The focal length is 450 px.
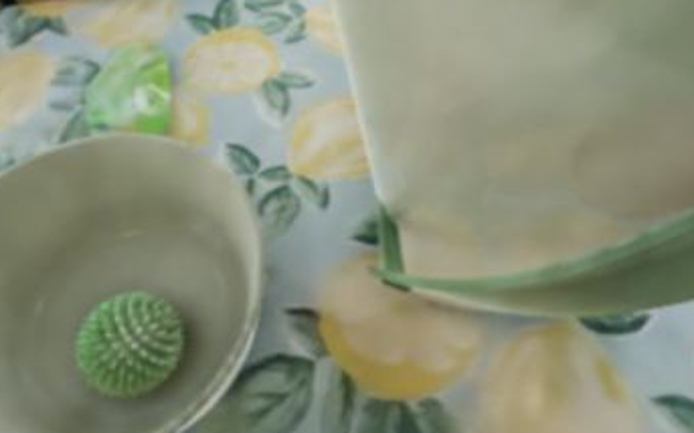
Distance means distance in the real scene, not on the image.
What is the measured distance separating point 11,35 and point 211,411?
347 mm

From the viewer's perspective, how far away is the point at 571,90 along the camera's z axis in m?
0.091

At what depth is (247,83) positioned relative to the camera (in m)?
0.318

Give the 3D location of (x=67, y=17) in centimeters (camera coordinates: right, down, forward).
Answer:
(-23.8, -17.0, 35.6)

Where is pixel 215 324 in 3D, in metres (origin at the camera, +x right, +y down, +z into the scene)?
(-0.067, 0.053, 0.223)

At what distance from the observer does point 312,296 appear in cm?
23.9

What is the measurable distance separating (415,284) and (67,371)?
0.612 feet

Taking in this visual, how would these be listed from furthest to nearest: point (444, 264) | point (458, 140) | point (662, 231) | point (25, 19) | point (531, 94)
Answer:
point (25, 19) > point (444, 264) > point (458, 140) > point (531, 94) > point (662, 231)

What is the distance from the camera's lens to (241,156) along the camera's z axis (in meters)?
0.285

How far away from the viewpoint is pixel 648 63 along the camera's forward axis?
0.080 m

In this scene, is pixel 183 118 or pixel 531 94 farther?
pixel 183 118

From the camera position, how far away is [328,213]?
265 millimetres

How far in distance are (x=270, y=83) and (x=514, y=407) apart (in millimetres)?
250

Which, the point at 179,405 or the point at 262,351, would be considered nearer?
the point at 179,405

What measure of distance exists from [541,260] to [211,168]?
0.471ft

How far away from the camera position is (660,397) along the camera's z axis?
0.220 metres

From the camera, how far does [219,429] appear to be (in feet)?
0.682

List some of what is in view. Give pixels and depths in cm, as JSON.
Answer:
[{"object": "spiky green ball", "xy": [144, 326], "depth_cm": 19.1}, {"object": "green wrapper", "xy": [136, 69], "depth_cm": 31.2}]
